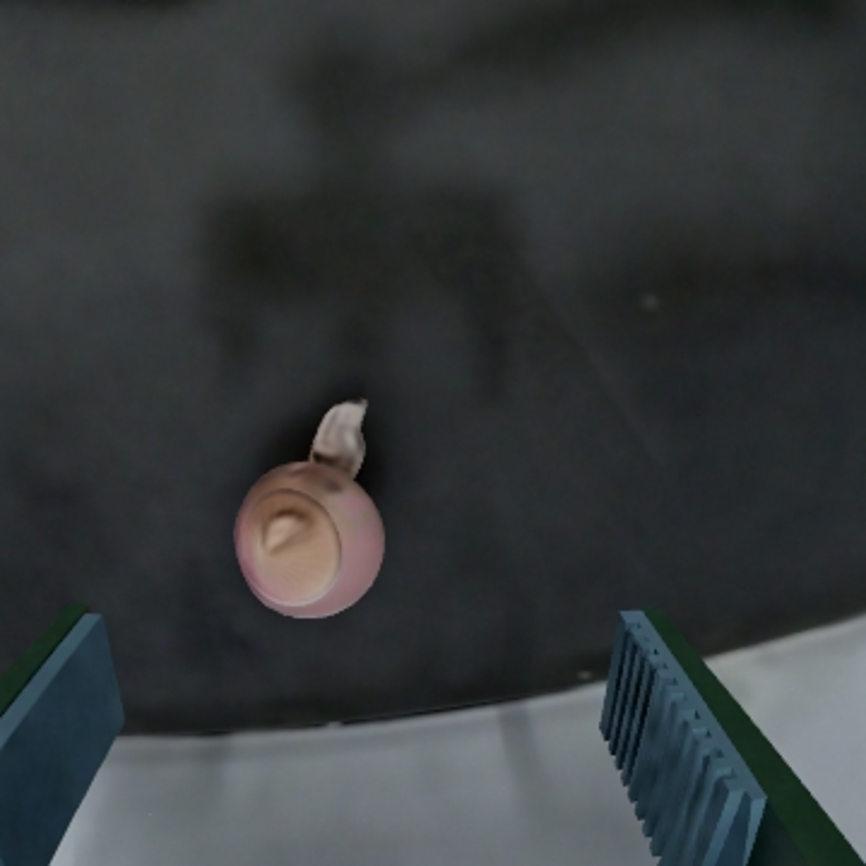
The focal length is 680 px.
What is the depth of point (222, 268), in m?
0.146
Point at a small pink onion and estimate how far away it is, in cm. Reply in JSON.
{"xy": [292, 552], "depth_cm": 14.1}
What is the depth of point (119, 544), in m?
0.180
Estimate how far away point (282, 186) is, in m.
0.138
